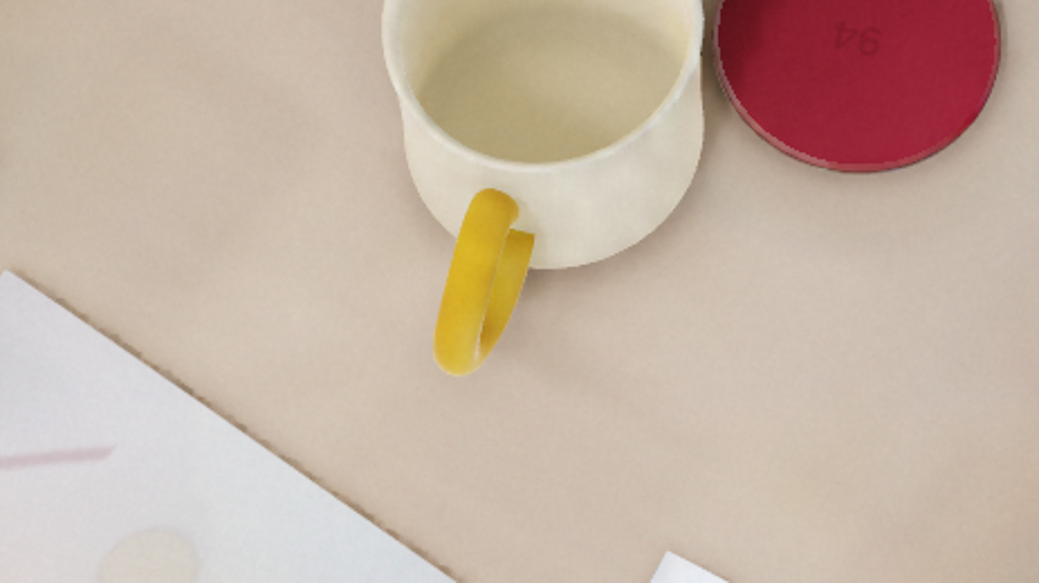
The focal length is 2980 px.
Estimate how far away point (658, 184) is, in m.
0.916
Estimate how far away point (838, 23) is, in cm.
97.5
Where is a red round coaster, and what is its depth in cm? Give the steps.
Position in the image: (905, 54)
Edge pixels: (711, 41), (1000, 41)
Size in the image = 1000 - 711 = 289 px
Real size ≈ 9.5 cm
Depth = focal length · real size / size in the image = 2980 · 9.5 / 289 = 98.0 cm
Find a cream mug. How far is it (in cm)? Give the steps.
Position in the image: (526, 28)
Edge pixels: (403, 142), (699, 93)
Size in the image = √((699 - 403)² + (142 - 93)²) = 300 px
Real size ≈ 9.2 cm
Depth = focal length · real size / size in the image = 2980 · 9.2 / 300 = 91.4 cm
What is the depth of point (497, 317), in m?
0.906
